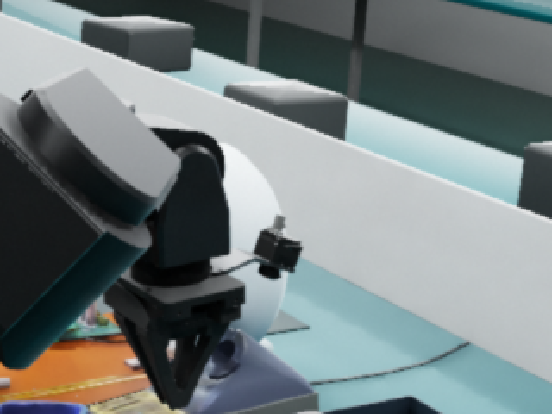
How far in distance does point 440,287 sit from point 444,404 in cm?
22.6

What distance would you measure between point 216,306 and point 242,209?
0.276 meters

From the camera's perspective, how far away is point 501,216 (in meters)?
1.454

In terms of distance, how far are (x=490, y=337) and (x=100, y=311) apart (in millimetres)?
411

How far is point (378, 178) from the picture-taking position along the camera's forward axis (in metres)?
1.621

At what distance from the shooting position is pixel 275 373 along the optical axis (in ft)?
4.052

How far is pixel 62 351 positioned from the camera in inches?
54.10

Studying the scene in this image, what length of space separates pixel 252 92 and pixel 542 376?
92.0cm

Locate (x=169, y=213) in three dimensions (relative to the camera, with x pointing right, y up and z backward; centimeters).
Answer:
(-7.0, -0.4, -94.9)

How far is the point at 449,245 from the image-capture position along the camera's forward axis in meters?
1.526

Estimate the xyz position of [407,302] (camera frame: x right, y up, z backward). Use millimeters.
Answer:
(148, -107, -1593)

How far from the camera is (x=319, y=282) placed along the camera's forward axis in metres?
1.678

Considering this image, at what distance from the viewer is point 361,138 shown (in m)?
2.492

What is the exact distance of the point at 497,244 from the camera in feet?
4.797

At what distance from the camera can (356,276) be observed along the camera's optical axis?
65.78 inches

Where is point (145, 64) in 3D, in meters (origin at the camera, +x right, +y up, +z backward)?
(-0.265, 0.290, -2.922)
